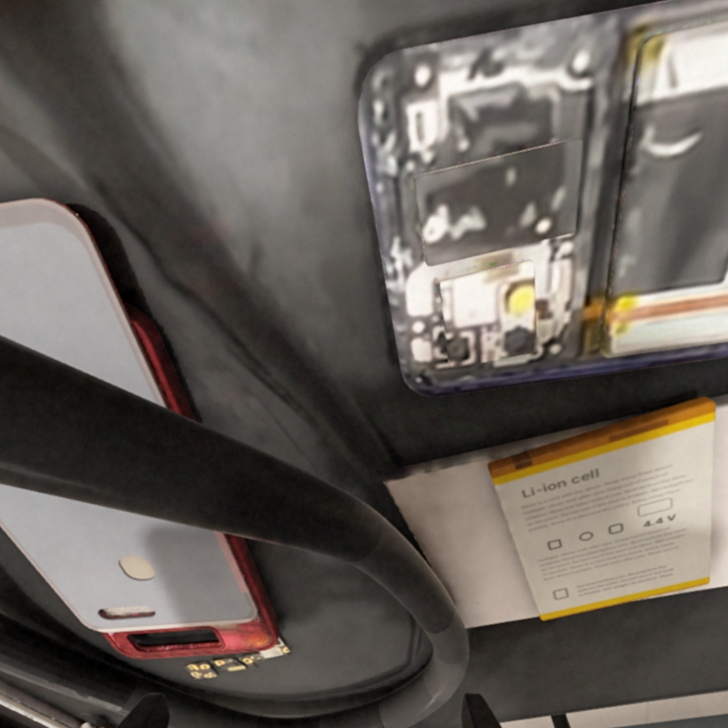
estimated depth of the white battery at pixel column 617, row 516: 0.12 m
less depth (pixel column 192, row 548 vs the phone housing at pixel column 583, row 230): The phone housing at pixel column 583, row 230
lens-to-black hose at pixel column 22, row 399 distance: 0.04 m
pixel column 375, row 685 depth estimate: 0.19 m
nearer the camera, pixel column 650, row 542 or pixel column 302, row 542: Pixel column 302, row 542
